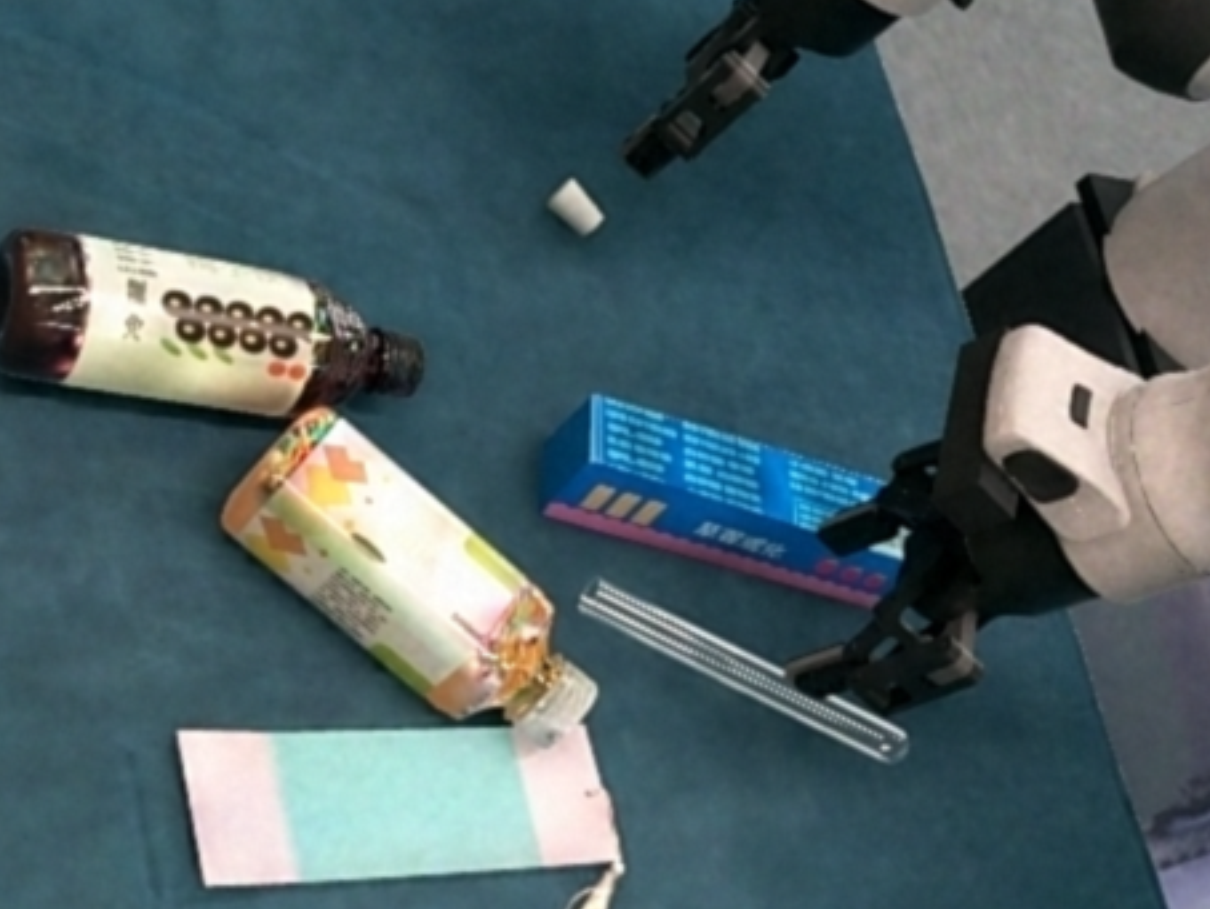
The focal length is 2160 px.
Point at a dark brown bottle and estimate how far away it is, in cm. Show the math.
Position in the image: (153, 326)
Edges: (173, 399), (197, 256)
Apparent span = sqrt((197 - 173)^2 + (399 - 256)^2) = 145 px
Actual span: about 6.4 cm
Distance = focal length * actual span / apparent span = 2160 * 6.4 / 145 = 95.3 cm
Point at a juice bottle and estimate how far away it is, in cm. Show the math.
Position in the image: (369, 545)
Edges: (352, 635), (455, 516)
Apparent span = sqrt((455 - 352)^2 + (635 - 516)^2) = 157 px
Actual span: about 7.2 cm
Distance = focal length * actual span / apparent span = 2160 * 7.2 / 157 = 99.1 cm
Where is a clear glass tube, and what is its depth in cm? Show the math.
Position in the image: (699, 657)
Edges: (584, 592), (906, 752)
Apparent span = sqrt((906 - 584)^2 + (752 - 592)^2) = 360 px
Actual span: about 19.3 cm
Distance = focal length * actual span / apparent span = 2160 * 19.3 / 360 = 115.8 cm
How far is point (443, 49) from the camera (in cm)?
118.8
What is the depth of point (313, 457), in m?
0.952
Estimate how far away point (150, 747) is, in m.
0.911
